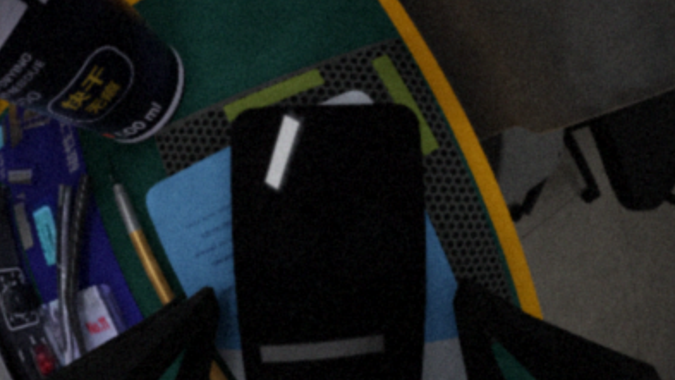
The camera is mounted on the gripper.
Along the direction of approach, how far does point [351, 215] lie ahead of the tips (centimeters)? 2.3 cm.
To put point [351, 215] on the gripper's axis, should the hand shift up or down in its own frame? Shift up.
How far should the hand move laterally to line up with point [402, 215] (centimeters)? About 2.5 cm right, I think.
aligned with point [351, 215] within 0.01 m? No.
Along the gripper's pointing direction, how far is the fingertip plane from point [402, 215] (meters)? About 0.023 m.
